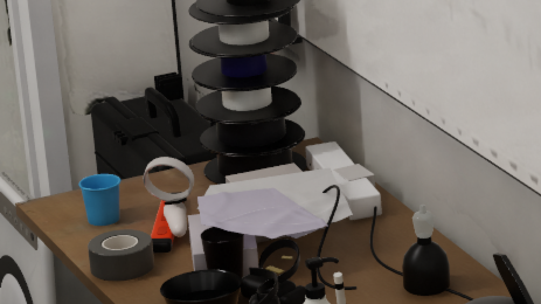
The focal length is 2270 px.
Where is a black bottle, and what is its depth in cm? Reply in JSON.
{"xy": [420, 268], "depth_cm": 381.5}
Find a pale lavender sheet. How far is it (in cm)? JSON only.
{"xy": [275, 218], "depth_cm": 394.8}
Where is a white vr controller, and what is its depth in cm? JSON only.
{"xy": [177, 220], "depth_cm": 406.4}
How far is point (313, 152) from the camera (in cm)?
434.9
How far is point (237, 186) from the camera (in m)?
4.119
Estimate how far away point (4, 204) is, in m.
4.972
